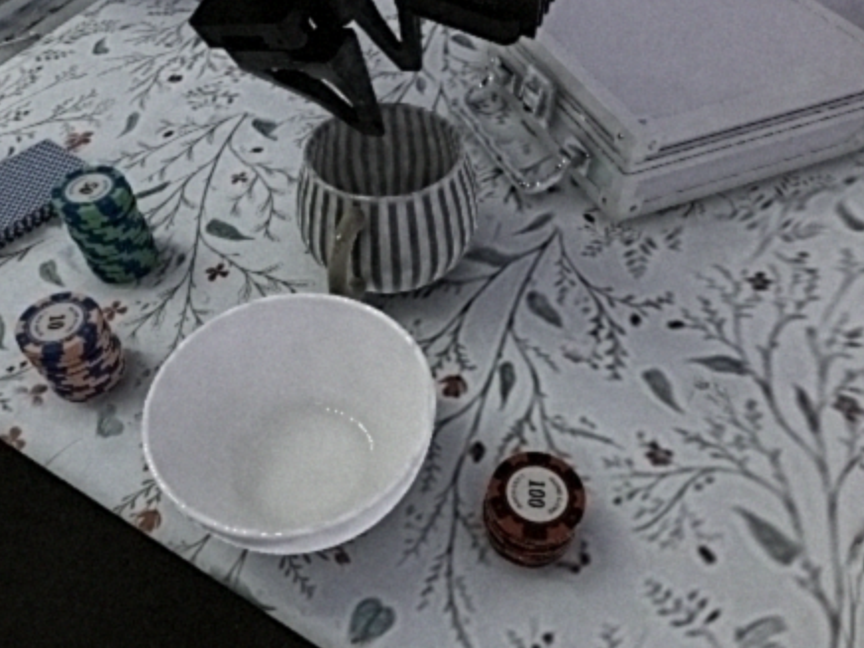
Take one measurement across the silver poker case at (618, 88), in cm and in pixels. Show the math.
Real span ≈ 25.3 cm
Edges: (474, 132), (848, 19)
Span in pixels = √((848 - 474)² + (132 - 19)²) = 391 px
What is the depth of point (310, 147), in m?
0.37
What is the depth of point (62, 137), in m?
0.51
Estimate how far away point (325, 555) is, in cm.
30.6
